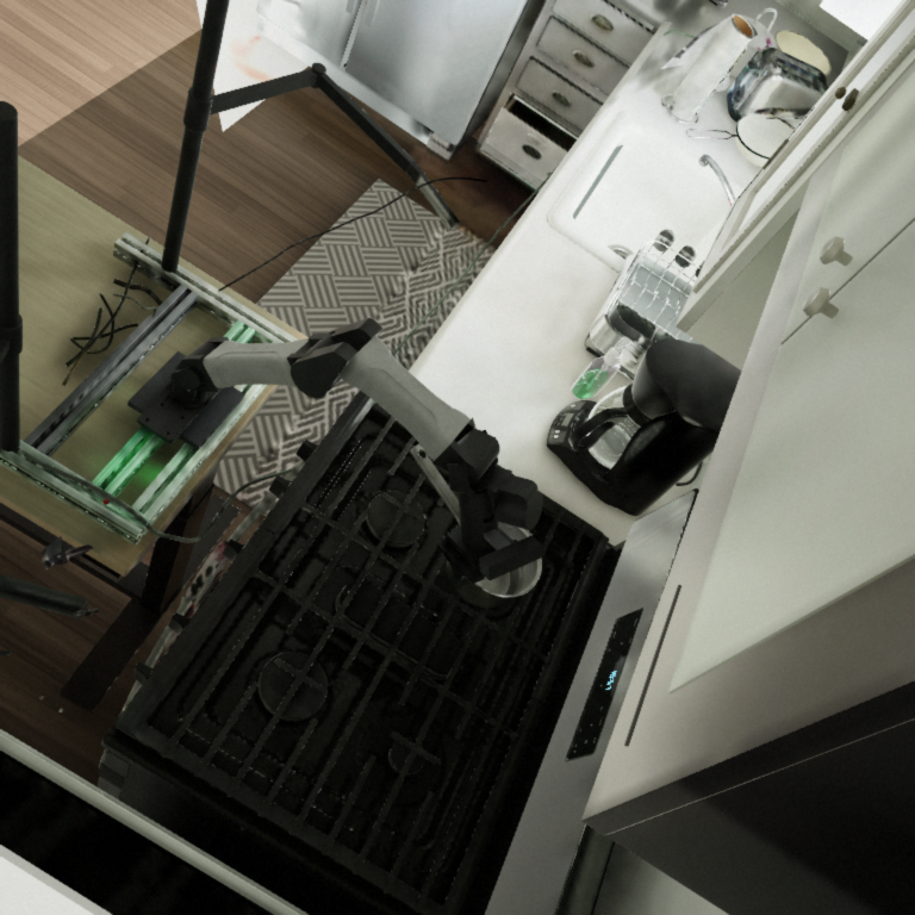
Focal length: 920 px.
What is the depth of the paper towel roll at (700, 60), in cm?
268.3
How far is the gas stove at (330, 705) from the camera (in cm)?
137.2
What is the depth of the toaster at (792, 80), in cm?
263.4
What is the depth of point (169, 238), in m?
1.66
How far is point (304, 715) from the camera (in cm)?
137.7
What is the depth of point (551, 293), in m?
2.07
